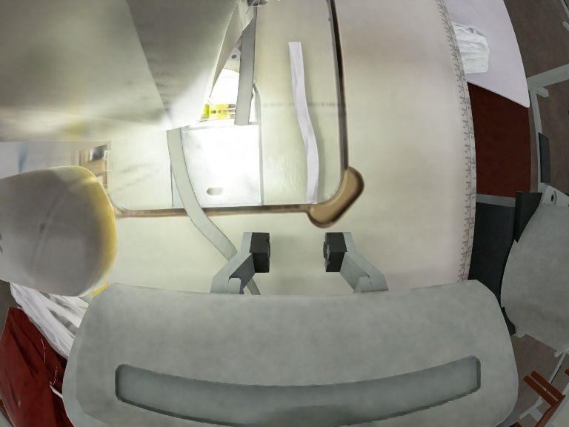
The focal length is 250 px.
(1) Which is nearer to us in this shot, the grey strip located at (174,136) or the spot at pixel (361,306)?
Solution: spot at pixel (361,306)
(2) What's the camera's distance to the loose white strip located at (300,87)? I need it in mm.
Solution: 153
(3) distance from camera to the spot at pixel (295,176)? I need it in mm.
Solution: 168
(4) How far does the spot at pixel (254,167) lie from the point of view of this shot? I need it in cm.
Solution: 16.6
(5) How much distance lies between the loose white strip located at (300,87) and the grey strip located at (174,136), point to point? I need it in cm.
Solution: 9.3
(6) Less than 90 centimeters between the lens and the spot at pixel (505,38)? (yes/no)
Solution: yes
